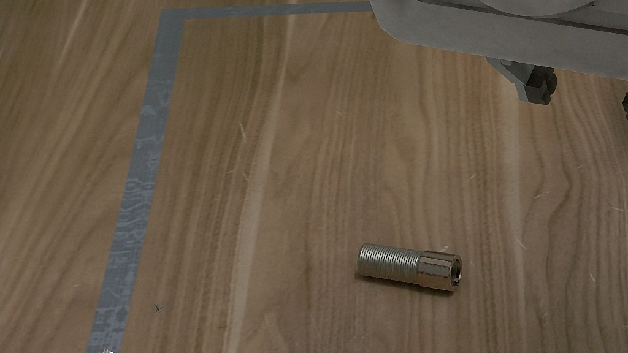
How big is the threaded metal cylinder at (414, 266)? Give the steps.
True span ≈ 6.6 cm
Edge pixels: (357, 258), (461, 274)
Span in pixels = √((461 − 357)² + (274 − 258)²) = 105 px
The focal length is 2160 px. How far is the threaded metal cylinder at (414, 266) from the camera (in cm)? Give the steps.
Distance from the camera = focal length × true span / span in pixels = 2160 × 6.6 / 105 = 135.8 cm
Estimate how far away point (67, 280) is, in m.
1.395
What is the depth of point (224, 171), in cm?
150.3
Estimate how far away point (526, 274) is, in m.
1.362
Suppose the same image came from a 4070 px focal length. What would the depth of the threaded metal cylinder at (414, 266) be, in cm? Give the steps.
Distance from the camera = focal length × true span / span in pixels = 4070 × 6.6 / 105 = 255.8 cm
